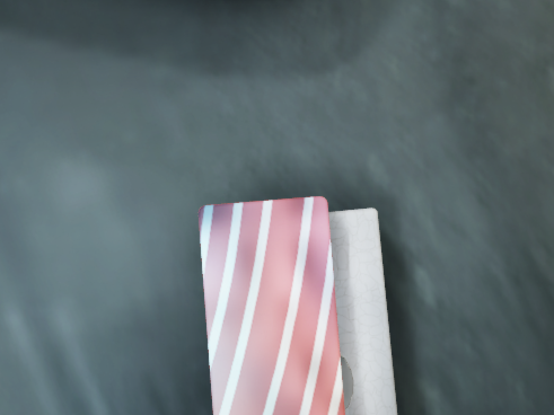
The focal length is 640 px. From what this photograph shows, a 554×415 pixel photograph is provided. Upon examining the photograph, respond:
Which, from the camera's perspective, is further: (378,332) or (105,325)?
(105,325)

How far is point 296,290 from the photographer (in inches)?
4.91

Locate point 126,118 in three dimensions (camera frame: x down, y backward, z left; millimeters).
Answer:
(-22, -161, 38)

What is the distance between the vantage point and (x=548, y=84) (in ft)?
0.524

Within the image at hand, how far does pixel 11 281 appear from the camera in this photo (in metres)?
0.160

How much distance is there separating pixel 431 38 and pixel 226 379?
98 millimetres

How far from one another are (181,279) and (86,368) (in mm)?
32

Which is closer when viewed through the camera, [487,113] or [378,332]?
[378,332]

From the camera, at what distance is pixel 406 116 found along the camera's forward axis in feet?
0.525

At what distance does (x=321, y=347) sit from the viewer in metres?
0.124

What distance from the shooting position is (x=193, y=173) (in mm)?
160

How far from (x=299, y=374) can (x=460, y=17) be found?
0.099 m

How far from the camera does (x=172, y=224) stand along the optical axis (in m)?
0.160

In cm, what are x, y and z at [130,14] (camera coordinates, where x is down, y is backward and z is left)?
(-4.9, -16.3, 3.7)

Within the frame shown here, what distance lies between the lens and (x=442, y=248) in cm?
15.8

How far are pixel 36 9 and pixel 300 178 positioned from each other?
0.262 ft

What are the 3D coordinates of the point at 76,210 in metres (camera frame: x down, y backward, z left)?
(0.001, -0.161, 0.050)

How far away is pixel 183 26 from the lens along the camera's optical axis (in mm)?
162

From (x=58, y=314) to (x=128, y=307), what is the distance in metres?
0.018

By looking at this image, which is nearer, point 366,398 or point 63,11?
point 366,398

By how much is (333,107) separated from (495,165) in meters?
0.043
